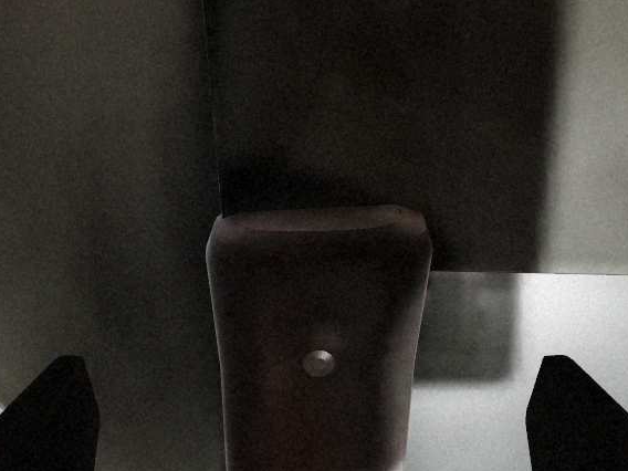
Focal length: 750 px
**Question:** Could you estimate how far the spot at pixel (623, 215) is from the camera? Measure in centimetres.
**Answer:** Depth: 11.9cm.

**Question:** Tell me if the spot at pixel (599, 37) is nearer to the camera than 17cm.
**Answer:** yes

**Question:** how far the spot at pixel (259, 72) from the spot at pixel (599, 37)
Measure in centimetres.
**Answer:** roughly 4.8cm

